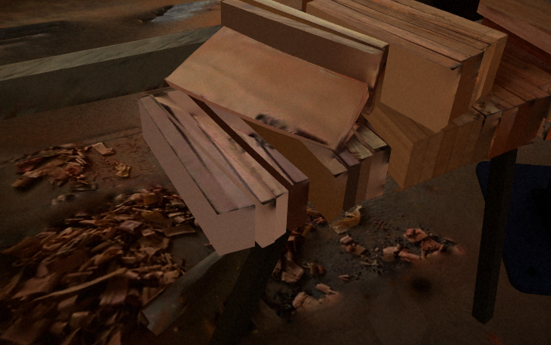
### Depth difference? the point at (550, 265) vs. the orange-brown wooden block at pixel (516, 134).
0.440 m

### Does the point at (236, 191) lie farther from the camera than the point at (549, 275)?
nope

### What is the Euclidean distance between the point at (389, 55) and the orange-brown wooden block at pixel (516, 134)?
0.211 m

### how far is the point at (302, 82) from the point at (550, 265) in real life
0.806 m

